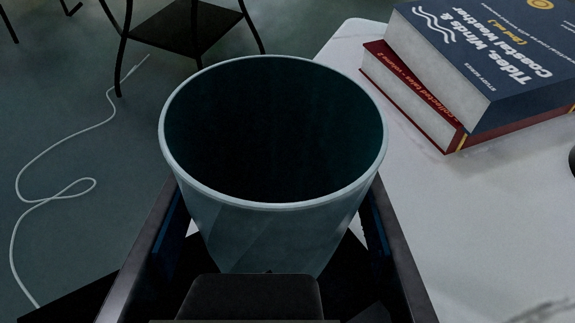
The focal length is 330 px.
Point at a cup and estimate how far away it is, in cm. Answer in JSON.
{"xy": [293, 197], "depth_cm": 21.4}
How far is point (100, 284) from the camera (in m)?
0.23
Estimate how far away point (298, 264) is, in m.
0.14
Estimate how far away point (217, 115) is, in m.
0.16
